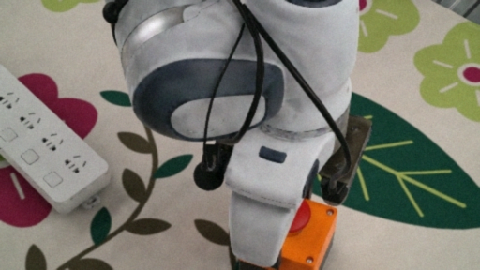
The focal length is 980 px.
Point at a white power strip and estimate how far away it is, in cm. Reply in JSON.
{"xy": [35, 137], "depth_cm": 107.5}
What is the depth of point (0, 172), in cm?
108.0
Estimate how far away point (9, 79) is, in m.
1.13
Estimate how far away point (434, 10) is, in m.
1.20
